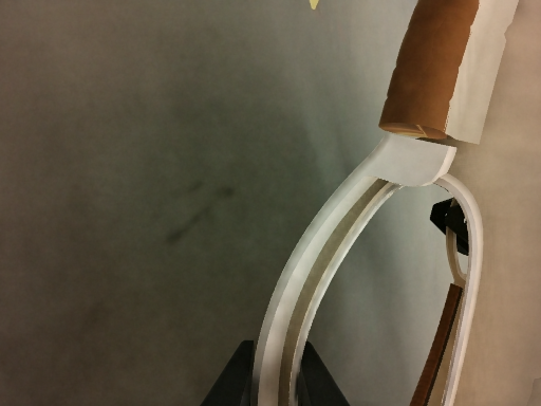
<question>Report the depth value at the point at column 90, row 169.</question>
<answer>17.5 centimetres</answer>
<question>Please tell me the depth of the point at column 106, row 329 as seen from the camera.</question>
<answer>16.9 centimetres</answer>
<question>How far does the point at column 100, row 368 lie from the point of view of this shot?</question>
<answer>16.4 centimetres</answer>
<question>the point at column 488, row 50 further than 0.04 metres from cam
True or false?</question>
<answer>true</answer>
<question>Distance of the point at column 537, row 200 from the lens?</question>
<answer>7.2 centimetres</answer>
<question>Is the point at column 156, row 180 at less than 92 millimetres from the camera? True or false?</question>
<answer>false</answer>
